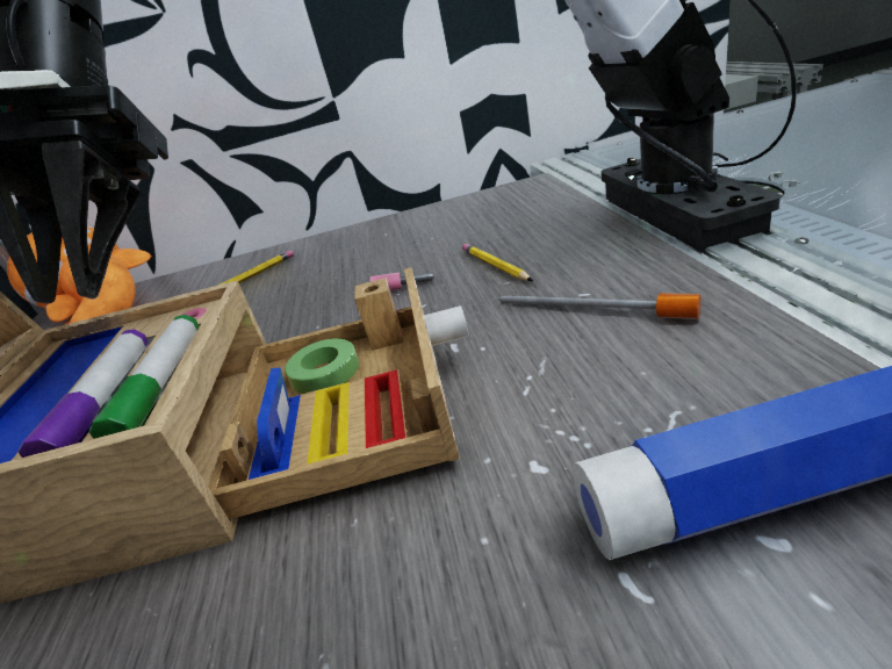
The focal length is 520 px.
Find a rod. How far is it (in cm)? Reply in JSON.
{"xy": [666, 308], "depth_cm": 35.1}
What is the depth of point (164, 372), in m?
0.289
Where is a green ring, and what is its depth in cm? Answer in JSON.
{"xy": [319, 380], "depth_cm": 34.4}
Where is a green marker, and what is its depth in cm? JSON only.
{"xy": [119, 409], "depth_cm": 24.9}
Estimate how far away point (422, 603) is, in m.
0.220
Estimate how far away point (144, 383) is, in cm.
27.1
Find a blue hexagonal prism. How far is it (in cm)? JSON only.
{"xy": [822, 434], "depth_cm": 20.2}
